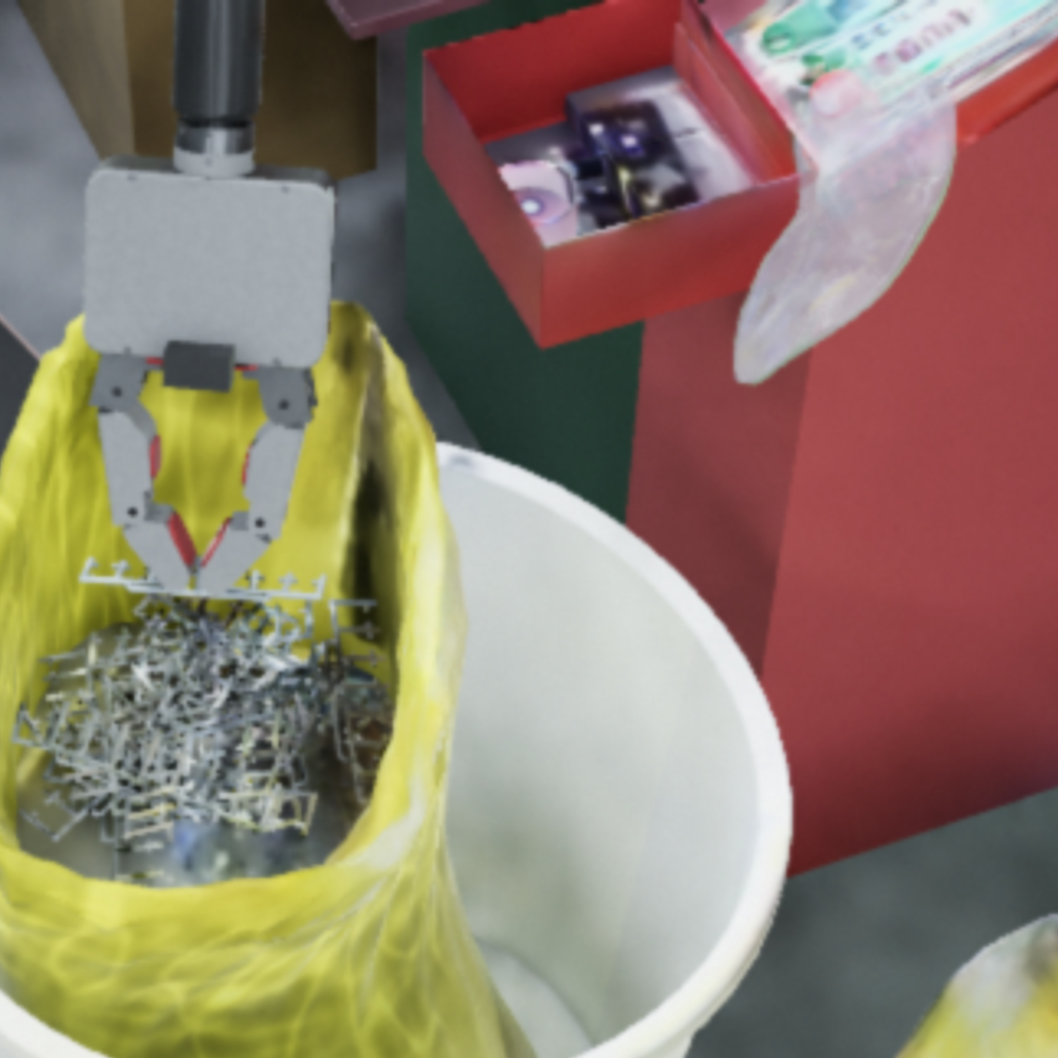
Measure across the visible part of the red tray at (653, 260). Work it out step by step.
Real size ≈ 21.6 cm
Edge pixels: (455, 207), (781, 114)
Size in the image = √((781 − 455)² + (207 − 114)²) = 339 px
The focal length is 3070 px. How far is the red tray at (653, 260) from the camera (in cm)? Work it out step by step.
Distance from the camera = focal length × real size ÷ size in the image = 3070 × 21.6 ÷ 339 = 195.6 cm
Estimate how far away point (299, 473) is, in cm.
207.4
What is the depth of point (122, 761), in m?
2.016
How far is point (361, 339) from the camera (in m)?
2.042
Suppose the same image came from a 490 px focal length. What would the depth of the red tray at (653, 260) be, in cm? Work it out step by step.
Distance from the camera = focal length × real size ÷ size in the image = 490 × 21.6 ÷ 339 = 31.2 cm
